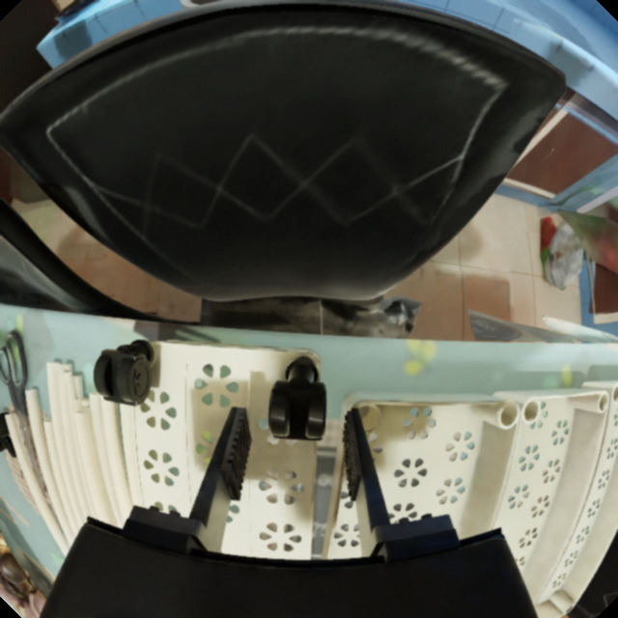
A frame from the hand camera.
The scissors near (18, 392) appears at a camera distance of 20.9cm.
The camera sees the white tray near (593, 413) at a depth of 17.7cm.
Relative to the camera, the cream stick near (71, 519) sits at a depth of 18.5cm.
